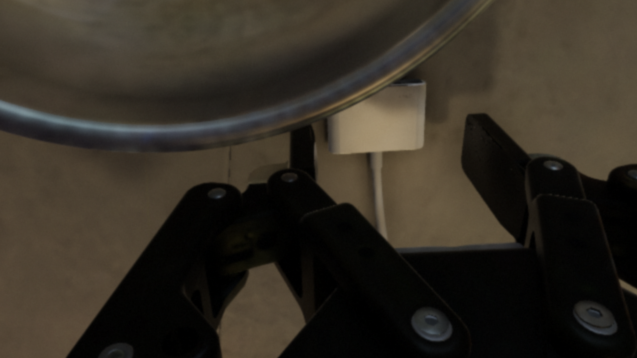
Find the offset of pixel (2, 323) from the fingertip point, expressed in the gripper frame. [millimetres] -> Pixel (2, 323) is 164 millimetres left, 93 millimetres down and 6 millimetres forward.
